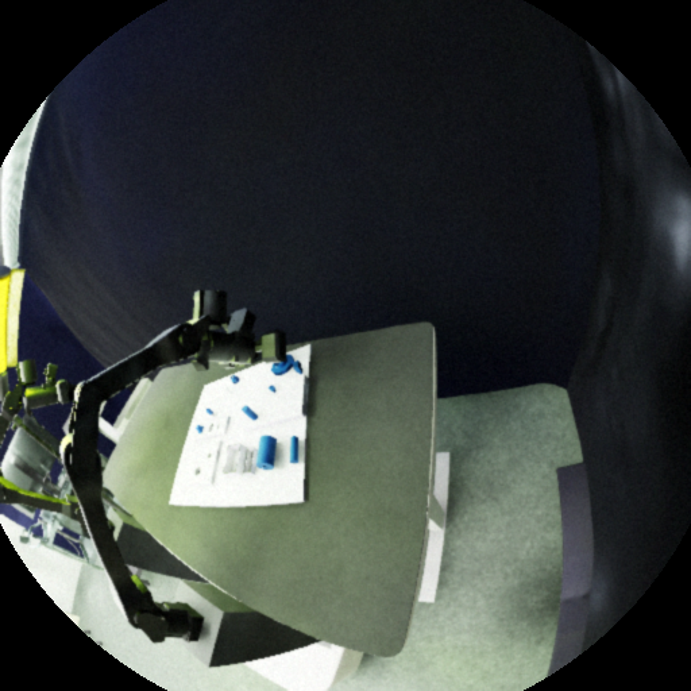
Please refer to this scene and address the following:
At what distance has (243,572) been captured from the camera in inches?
12.00

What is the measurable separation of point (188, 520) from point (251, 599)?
0.242 m

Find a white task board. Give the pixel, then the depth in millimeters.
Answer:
(224, 443), 532 millimeters

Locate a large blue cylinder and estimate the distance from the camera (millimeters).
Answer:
(269,441), 450 millimeters

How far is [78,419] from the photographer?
20.0 centimetres

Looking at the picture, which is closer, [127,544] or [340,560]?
[340,560]

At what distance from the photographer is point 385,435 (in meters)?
0.408

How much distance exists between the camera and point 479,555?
740 millimetres

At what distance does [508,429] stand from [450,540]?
575 mm

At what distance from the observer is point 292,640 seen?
0.339 m

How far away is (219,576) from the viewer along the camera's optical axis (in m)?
0.306

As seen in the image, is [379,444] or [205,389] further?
[205,389]

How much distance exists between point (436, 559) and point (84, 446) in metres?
1.159

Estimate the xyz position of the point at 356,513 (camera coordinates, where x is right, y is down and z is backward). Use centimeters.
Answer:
(1.6, 24.1, -33.2)

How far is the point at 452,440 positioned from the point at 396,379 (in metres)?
0.901

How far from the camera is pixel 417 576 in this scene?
235mm

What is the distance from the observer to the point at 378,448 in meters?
0.396

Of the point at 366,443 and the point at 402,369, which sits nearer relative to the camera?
the point at 366,443

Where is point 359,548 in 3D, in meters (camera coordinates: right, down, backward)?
(0.019, 0.276, -0.291)
